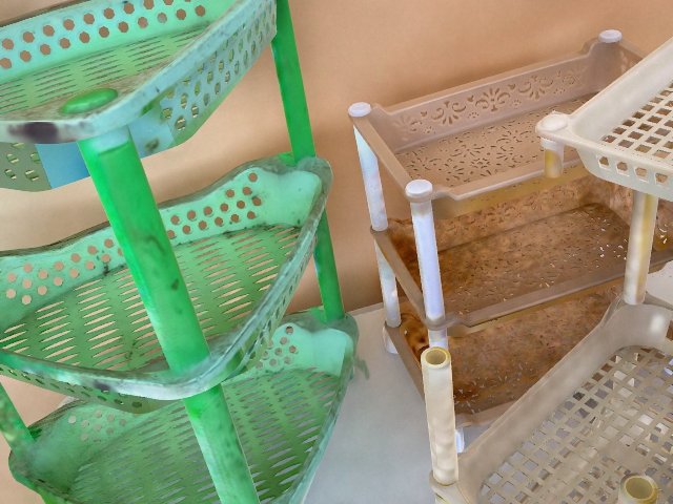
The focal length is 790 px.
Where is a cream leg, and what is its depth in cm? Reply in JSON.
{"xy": [439, 377], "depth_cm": 52.4}
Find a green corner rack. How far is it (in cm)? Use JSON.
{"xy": [90, 132], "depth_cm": 44.1}
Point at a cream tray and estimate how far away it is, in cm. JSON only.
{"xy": [597, 116], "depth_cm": 60.9}
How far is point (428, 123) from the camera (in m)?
0.806
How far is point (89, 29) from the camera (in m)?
0.669
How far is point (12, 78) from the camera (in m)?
0.657
